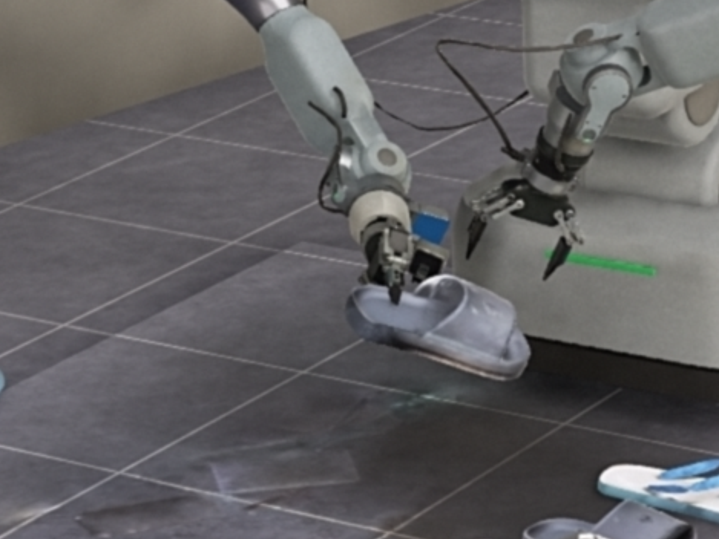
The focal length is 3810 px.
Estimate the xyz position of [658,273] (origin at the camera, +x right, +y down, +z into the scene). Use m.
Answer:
(0.378, 0.005, 4.824)

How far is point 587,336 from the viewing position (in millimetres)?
4910

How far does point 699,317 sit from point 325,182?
508 mm

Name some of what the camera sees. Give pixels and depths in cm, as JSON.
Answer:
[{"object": "plain grey slide sandal", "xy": [426, 326], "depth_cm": 463.7}]

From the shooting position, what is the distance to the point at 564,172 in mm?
4502

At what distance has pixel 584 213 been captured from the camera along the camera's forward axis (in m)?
4.911

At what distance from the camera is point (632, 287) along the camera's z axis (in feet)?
15.912

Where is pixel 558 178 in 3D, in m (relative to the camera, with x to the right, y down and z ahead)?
(0.235, -0.108, 4.508)

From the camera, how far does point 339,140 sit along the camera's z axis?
15.885ft

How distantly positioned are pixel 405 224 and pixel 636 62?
1.552 feet

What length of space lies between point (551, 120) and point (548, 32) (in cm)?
31.6

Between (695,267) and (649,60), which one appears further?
(695,267)

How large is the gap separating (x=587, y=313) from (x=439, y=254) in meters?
0.257

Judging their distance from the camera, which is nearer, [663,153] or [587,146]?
[587,146]

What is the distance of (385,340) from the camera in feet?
15.075

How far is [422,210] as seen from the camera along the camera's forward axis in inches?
190.32

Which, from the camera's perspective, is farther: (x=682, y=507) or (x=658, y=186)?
(x=658, y=186)

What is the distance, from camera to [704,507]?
4605mm
